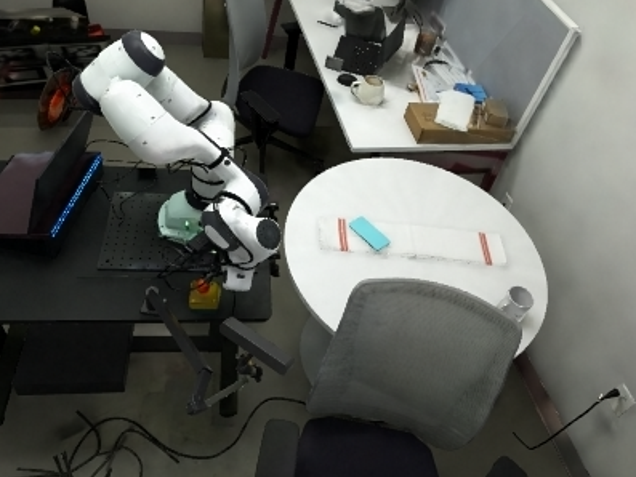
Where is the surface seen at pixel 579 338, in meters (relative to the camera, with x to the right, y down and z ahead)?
(1.017, 0.382, 2.110)

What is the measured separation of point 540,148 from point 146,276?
163.6 centimetres

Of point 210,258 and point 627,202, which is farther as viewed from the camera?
point 627,202

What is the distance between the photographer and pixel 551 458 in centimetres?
224.6

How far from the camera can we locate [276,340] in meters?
2.377

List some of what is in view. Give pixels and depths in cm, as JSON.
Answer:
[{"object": "grey mesh office chair", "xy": [425, 340], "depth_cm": 142.5}, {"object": "white kitchen towel", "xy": [478, 250], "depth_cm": 188.2}, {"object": "desk chair", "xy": [260, 104], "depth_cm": 232.7}, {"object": "laptop", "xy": [29, 178], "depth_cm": 163.4}]

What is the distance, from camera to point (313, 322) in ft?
8.002

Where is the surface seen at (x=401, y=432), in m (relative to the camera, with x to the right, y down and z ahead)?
(0.261, 0.596, 1.717)

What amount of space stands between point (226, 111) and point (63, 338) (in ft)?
3.760

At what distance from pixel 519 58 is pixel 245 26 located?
1.235 meters

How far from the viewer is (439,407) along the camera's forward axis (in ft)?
5.060

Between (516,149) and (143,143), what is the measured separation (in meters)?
1.789

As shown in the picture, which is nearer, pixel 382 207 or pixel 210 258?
pixel 210 258

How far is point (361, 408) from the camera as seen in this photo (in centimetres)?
172.5

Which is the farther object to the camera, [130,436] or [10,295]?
[130,436]

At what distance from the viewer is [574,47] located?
1.986 meters

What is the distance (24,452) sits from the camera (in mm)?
1947

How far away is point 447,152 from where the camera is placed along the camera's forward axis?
2.281 meters
